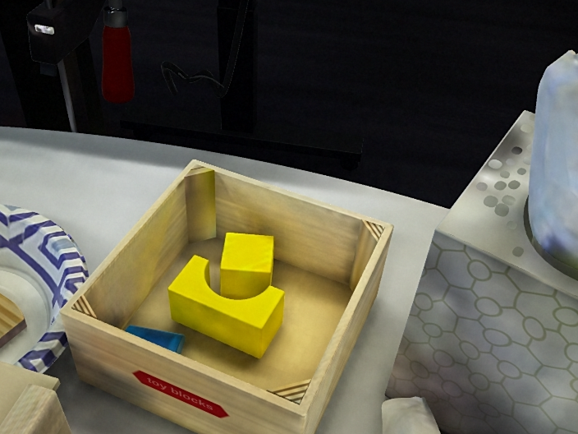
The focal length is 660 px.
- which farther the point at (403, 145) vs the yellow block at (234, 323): point at (403, 145)
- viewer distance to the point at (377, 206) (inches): 18.9
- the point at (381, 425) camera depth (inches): 14.1
